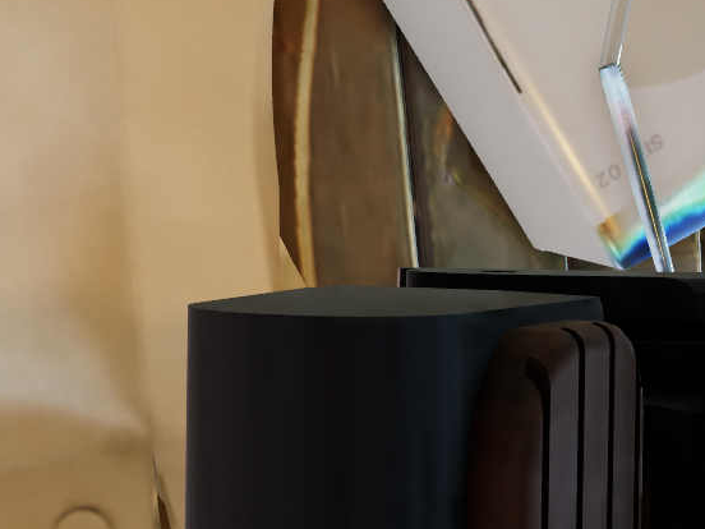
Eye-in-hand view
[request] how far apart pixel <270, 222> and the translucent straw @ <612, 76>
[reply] 103 mm
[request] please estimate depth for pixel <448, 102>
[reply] 374 mm
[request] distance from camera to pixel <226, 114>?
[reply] 329 mm
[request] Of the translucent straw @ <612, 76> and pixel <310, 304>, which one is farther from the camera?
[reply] The translucent straw @ <612, 76>
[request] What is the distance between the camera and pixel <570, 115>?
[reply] 349 mm
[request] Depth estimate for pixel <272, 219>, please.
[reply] 334 mm
